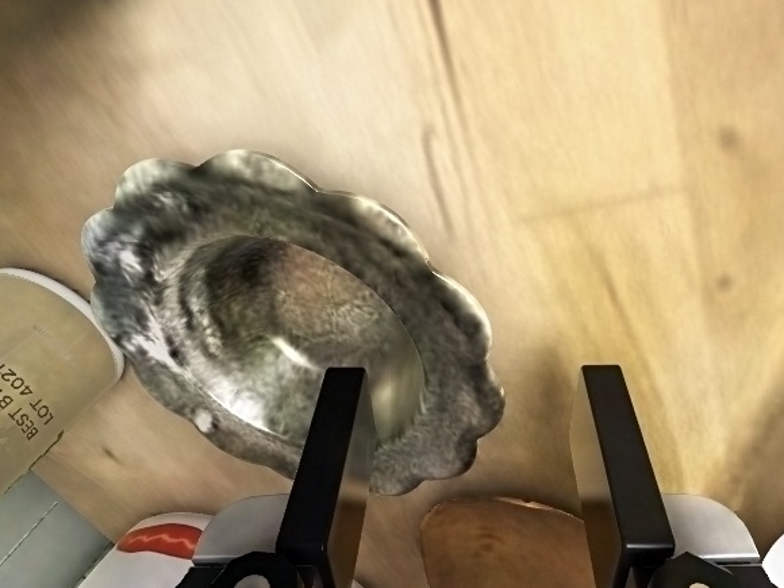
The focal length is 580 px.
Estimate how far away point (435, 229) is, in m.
0.123
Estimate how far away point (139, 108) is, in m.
0.122
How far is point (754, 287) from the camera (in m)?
0.113
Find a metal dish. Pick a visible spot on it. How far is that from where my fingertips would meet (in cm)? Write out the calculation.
Where the fingertips would meet: at (474, 396), depth ~ 11.4 cm
Metal dish: at (229, 249), depth ~ 12.4 cm
Ahead = object depth - fingertip depth = 12.4 - 11.4 = 1.0 cm
Right of the fingertips ~ -5.3 cm
Down from the fingertips ~ -3.0 cm
Distance = sqrt(ahead**2 + right**2 + down**2) = sqrt(1.0**2 + (-5.3)**2 + (-3.0)**2) = 6.2 cm
